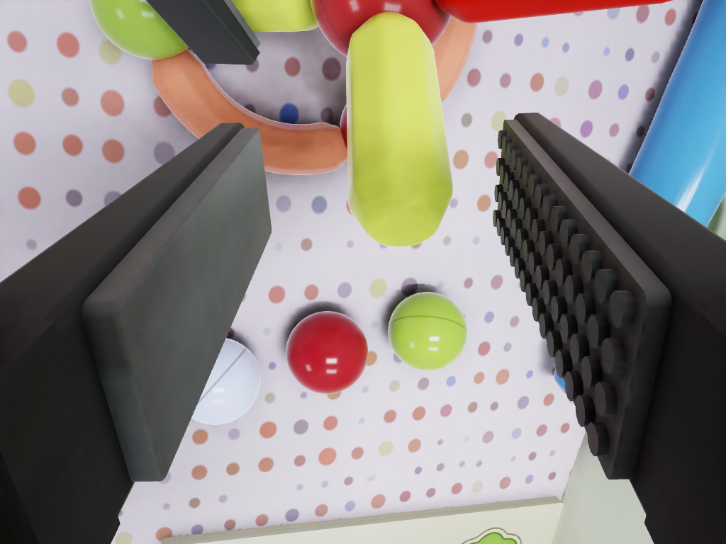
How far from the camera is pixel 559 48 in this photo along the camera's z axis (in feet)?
0.835

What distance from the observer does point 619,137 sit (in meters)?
0.279

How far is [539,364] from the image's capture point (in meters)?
0.312

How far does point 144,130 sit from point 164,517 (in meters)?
0.177

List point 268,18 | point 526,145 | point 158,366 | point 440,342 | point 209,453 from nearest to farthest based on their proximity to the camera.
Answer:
point 158,366 → point 526,145 → point 268,18 → point 440,342 → point 209,453

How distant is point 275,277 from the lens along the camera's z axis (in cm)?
25.2

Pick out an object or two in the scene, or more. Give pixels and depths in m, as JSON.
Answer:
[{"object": "green ball", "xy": [415, 329], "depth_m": 0.247}, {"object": "light green straight stick", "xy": [381, 196], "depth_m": 0.098}]

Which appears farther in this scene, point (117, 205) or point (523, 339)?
point (523, 339)

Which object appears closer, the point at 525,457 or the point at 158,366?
the point at 158,366

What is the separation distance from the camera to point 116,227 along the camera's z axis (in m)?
0.061

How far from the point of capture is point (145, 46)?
18.3cm

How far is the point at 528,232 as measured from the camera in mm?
85

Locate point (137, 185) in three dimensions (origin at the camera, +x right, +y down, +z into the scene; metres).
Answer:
(-0.028, -0.011, 0.074)

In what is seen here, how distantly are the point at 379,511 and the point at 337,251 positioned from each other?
0.149m

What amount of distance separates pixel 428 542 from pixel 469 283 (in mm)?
150

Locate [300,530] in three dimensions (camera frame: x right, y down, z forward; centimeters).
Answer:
(-3.1, 13.0, 29.5)

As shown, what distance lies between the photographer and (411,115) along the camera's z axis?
105mm

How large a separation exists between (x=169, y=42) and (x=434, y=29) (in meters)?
0.092
